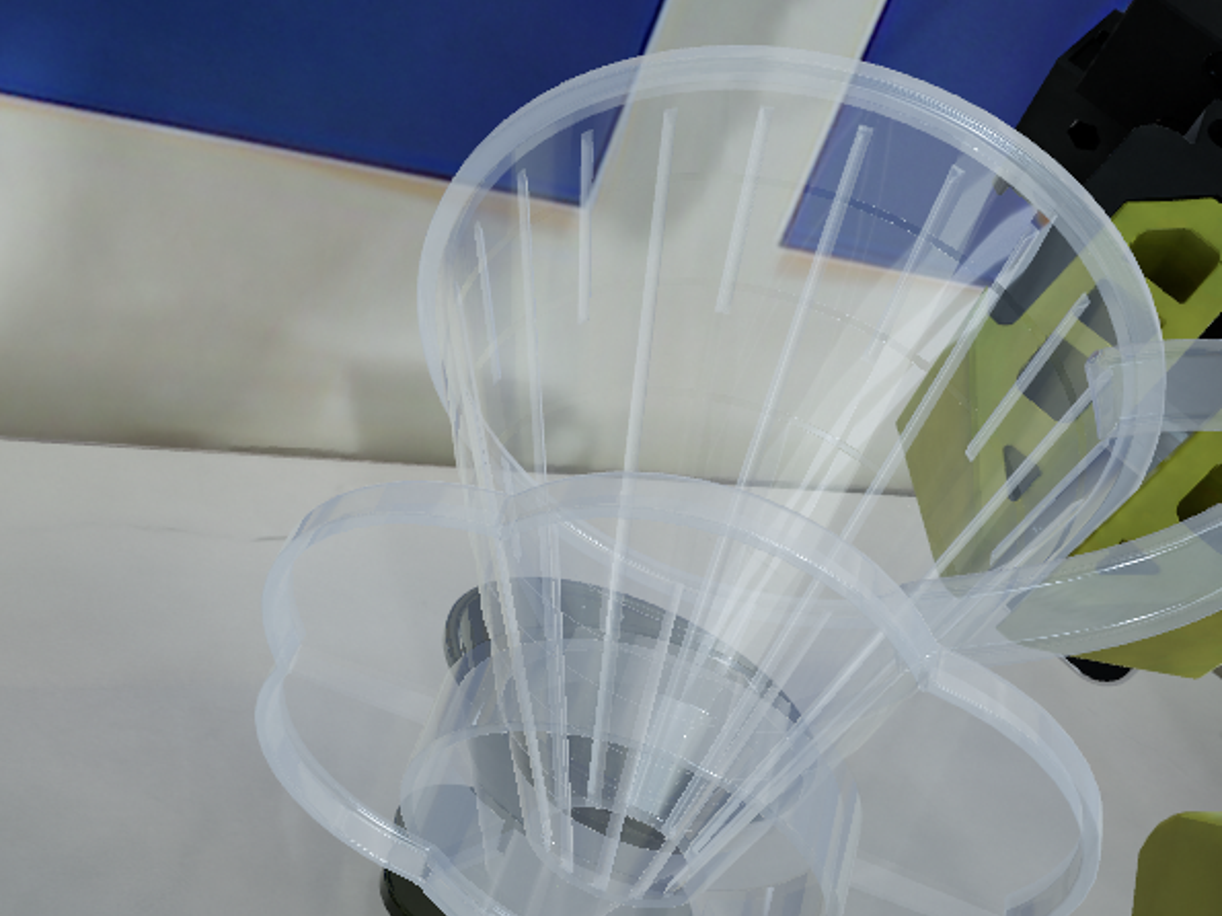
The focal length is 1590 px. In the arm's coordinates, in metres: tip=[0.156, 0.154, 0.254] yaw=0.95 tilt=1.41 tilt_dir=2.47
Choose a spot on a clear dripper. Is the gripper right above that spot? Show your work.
Clear dripper: at (670, 436)
Going straight down, the gripper lands: below the picture
Error right in the picture: about 0.032 m
Error up in the picture: about 0.103 m
Picture right, in the arm's axes = (cos(yaw), sin(yaw)) = (cos(0.95), sin(0.95)) = (0.582, 0.813)
Picture up, in the arm's axes = (-sin(yaw), cos(yaw)) = (-0.813, 0.582)
Move = error right * picture right + error up * picture up = 0.032 * (0.582, 0.813) + 0.103 * (-0.813, 0.582) = (-0.065, 0.086) m
New position = tip + move = (0.156, 0.154) + (-0.065, 0.086) = (0.091, 0.240) m
Length of the move = sqrt((-0.065)^2 + 0.086^2) = 0.108 m
Lined up (within 0.02 m)? 0.108 >= 0.02, so no
